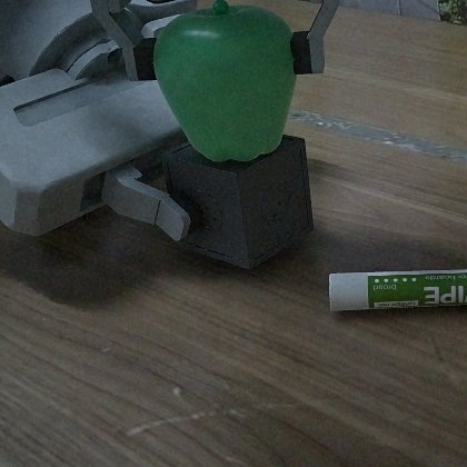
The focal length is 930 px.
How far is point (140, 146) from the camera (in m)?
0.487
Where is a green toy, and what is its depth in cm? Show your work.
Position in the image: (212, 96)
Edge pixels: (157, 83), (296, 78)
Size in the image = √((296 − 157)² + (83 − 78)²) = 139 px
Physical size ≈ 6.7 cm
Distance from the camera = focal length × physical size ÷ size in the image = 930 × 6.7 ÷ 139 = 44.8 cm
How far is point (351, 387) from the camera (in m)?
0.400
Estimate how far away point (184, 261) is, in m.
0.510
